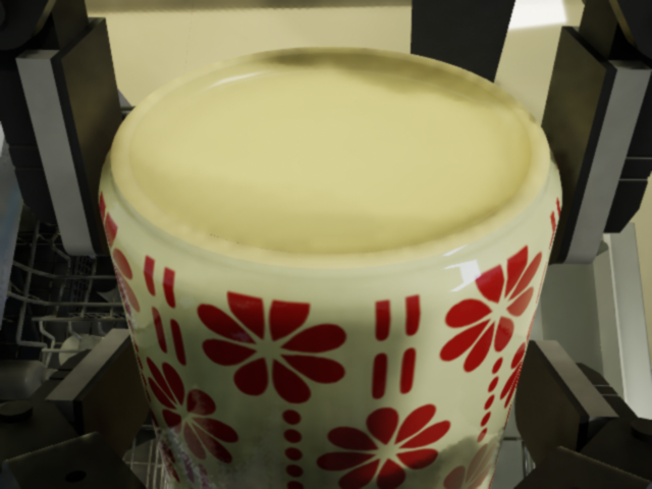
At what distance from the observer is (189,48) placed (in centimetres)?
137.5

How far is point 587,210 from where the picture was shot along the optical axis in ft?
0.350

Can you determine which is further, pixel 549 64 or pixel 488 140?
pixel 549 64

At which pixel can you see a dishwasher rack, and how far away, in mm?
[156, 457], 882 mm

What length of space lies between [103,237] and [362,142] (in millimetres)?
48

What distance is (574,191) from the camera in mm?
105

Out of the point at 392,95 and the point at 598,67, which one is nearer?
the point at 598,67

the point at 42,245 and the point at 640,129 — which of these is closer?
the point at 640,129

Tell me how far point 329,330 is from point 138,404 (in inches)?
3.00

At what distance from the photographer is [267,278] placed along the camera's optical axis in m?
0.083

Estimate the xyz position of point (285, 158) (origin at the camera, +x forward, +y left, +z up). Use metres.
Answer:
(0.108, 0.007, 0.014)

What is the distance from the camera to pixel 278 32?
1363mm

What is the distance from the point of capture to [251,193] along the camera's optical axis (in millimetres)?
100

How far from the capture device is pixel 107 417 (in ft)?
0.406

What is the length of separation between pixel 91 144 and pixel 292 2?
4.498 feet

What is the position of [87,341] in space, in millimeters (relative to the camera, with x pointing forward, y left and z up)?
(914, 340, -139)

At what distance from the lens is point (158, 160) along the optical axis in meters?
0.107

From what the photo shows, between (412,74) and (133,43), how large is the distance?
1.395m

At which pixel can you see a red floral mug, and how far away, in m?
[290,311], 0.083 m
